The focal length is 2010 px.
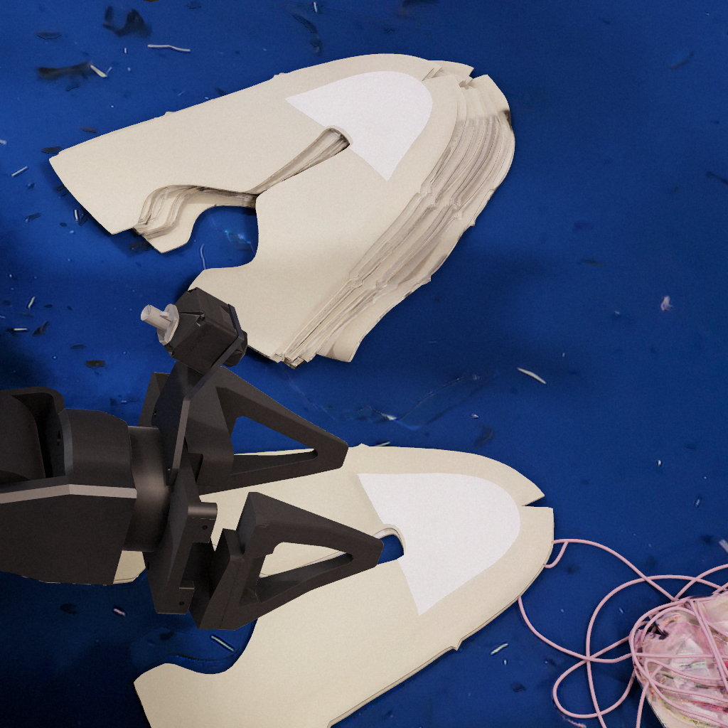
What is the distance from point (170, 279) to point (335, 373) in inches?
5.81

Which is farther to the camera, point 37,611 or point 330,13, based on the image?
point 330,13

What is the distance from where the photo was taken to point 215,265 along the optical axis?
57.41 inches

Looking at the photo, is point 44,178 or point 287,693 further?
point 44,178

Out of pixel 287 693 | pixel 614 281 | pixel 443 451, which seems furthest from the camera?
pixel 614 281

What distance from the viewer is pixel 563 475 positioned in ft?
4.415

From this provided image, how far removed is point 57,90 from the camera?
156.9 centimetres

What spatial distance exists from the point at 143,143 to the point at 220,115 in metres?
0.064

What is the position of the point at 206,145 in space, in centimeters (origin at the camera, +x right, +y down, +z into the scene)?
(-11.8, -16.4, 150.2)

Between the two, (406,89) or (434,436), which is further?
(406,89)

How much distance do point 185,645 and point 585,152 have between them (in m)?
0.517

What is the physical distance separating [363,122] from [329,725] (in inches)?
19.64

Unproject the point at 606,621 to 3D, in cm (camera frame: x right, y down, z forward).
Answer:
(15.4, 16.3, 127.6)

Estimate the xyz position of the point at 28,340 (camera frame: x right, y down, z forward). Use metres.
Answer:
(-0.236, -0.016, 1.413)

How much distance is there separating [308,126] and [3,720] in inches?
20.54

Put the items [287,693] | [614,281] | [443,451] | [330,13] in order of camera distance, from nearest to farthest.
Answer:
[287,693]
[443,451]
[614,281]
[330,13]

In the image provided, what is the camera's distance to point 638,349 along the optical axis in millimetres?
1413

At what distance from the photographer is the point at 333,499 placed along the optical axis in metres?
1.325

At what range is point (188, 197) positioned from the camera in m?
1.492

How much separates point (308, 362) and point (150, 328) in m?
0.116

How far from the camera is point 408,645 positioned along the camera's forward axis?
4.125ft

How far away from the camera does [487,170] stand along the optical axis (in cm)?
150.9

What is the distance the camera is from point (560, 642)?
126.6 cm
